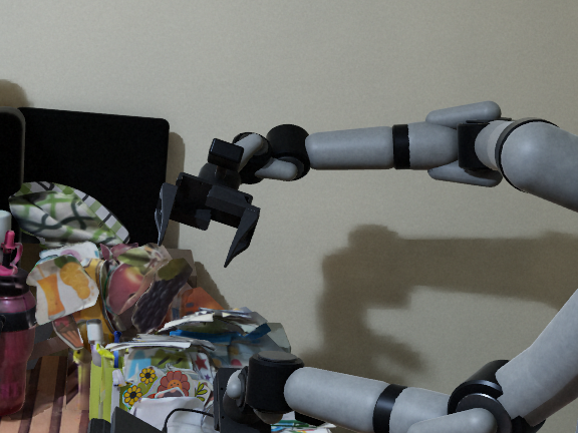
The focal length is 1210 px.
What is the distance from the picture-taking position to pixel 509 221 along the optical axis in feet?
6.682

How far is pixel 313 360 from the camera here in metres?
2.052

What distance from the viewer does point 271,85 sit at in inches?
75.93

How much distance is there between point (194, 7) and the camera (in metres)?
1.884

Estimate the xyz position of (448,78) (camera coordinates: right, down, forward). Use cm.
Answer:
(25.8, -22.3, 196.3)

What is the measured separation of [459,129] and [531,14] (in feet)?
1.309

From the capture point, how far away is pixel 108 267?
172.6 centimetres

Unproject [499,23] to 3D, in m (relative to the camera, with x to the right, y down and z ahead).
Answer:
(0.339, -0.311, 1.952)

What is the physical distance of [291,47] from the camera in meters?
1.918

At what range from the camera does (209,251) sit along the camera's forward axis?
1.981 metres

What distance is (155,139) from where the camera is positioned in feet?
6.143

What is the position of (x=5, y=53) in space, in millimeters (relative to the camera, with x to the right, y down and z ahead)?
(-423, -243, 1865)

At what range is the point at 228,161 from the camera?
5.090ft
